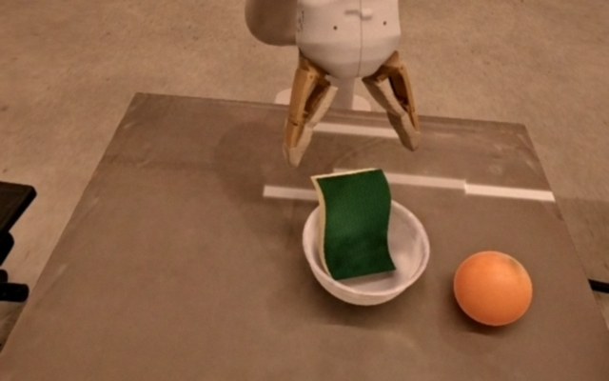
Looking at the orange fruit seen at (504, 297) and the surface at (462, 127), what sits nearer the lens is the orange fruit seen at (504, 297).
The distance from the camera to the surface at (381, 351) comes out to 47.4 cm.
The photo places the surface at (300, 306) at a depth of 50.4 cm.
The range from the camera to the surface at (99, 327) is 47.6 cm.
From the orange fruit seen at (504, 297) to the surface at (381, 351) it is 13.0 cm.
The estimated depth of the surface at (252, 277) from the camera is 52.5 cm.
